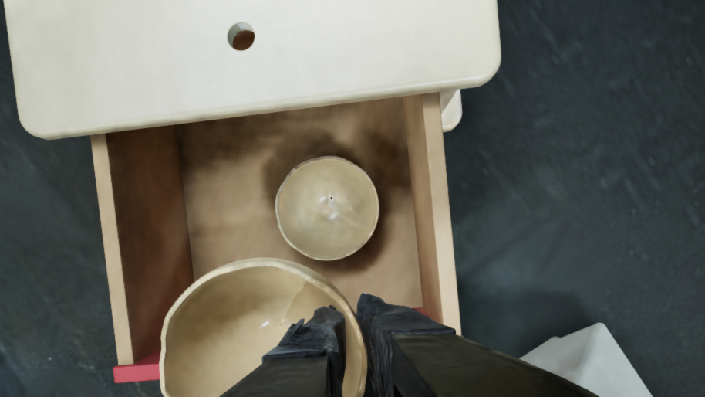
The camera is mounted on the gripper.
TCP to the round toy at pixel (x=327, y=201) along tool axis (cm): 14.8
